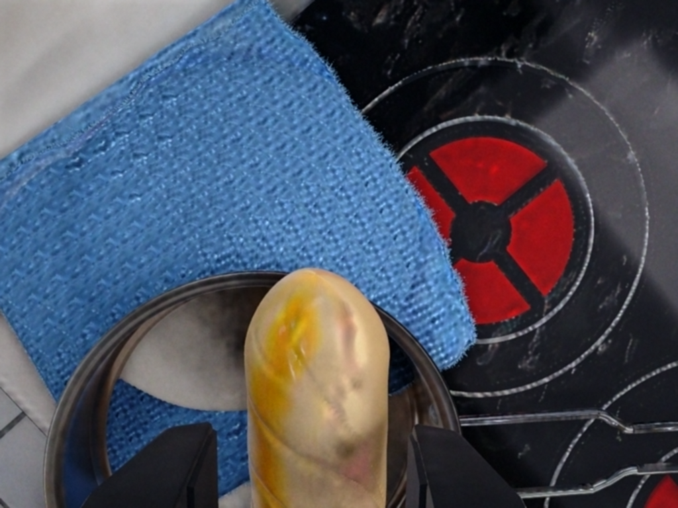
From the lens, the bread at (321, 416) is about 15.3 cm away.
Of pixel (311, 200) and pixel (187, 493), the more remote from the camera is pixel (311, 200).
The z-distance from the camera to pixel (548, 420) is 18.0 cm.
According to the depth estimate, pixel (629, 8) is 20.0 cm from the camera.
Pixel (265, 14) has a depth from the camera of 19.1 cm.
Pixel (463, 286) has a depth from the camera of 20.8 cm.
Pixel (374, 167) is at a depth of 19.7 cm.
